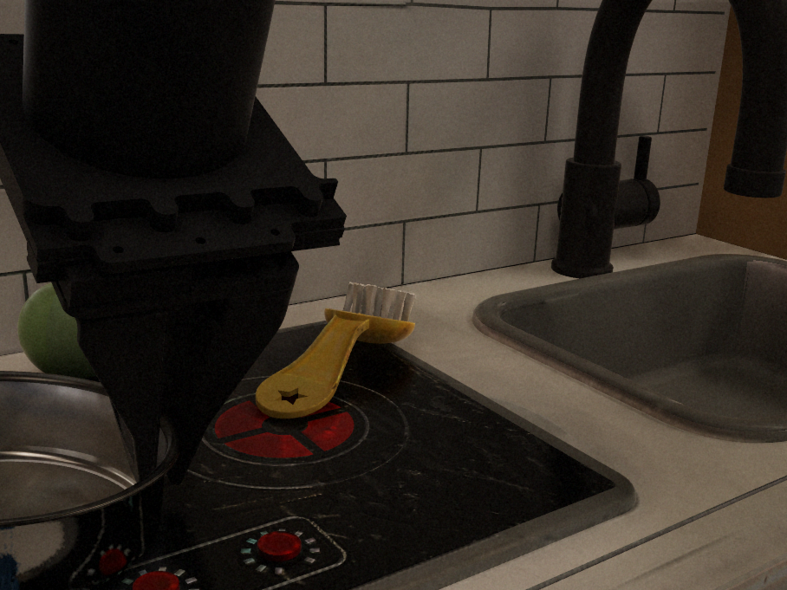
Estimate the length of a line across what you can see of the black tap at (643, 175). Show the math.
Real size ≈ 5.3 cm
Edge pixels: (640, 136), (648, 223)
Size in pixels = √((648 - 640)² + (223 - 136)²) = 87 px
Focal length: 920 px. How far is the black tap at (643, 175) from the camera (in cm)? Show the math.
Depth = focal length · real size / size in pixels = 920 · 5.3 / 87 = 56.0 cm
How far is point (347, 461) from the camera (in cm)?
31.5
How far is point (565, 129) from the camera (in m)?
0.550
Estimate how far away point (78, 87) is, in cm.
21.0
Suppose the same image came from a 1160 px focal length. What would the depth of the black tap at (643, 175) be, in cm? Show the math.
Depth = focal length · real size / size in pixels = 1160 · 5.3 / 87 = 70.7 cm
